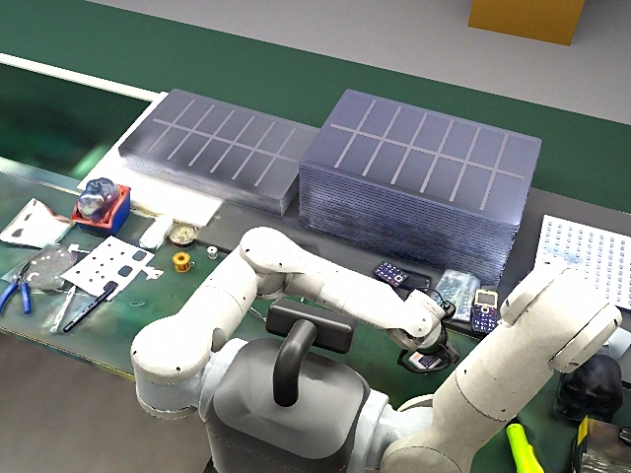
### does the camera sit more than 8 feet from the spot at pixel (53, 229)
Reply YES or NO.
NO

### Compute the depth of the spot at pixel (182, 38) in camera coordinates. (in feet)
roughly 7.8 feet

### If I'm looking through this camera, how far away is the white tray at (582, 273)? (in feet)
roughly 5.3 feet

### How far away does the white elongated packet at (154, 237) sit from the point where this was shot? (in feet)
roughly 5.6 feet

